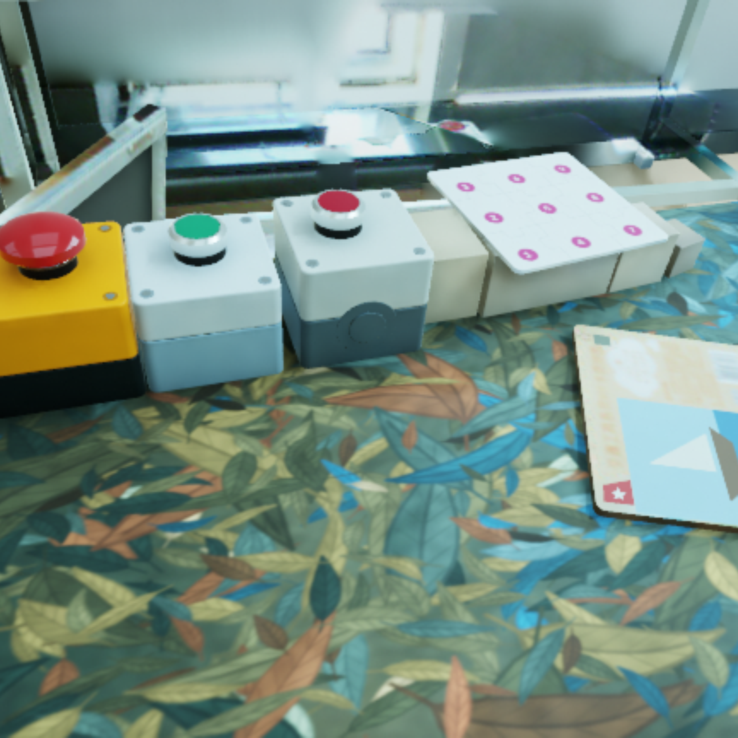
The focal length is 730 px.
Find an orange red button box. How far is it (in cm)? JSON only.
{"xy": [48, 310], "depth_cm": 34.0}
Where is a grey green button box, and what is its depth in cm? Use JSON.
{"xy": [233, 299], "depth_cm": 37.0}
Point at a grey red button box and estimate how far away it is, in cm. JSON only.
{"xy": [369, 292], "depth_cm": 39.8}
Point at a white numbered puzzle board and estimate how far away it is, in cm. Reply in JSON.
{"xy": [538, 209], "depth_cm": 48.0}
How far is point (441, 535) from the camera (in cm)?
34.9
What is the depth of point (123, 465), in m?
0.358
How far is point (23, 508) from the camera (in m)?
0.335
